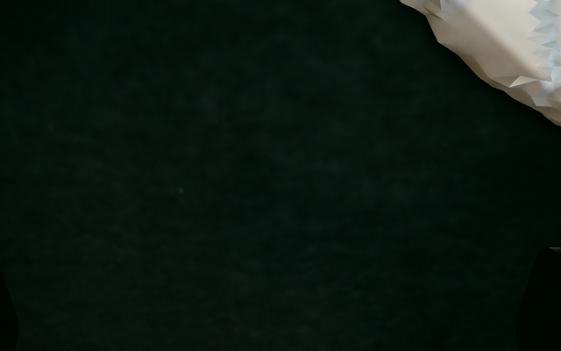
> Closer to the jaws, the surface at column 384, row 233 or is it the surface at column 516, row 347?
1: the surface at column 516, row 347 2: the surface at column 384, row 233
2
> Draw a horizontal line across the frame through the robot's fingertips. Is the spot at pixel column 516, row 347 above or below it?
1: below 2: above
1
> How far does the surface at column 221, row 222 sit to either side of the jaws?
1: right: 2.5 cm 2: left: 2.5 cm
2
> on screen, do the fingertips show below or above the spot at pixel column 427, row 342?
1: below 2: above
2
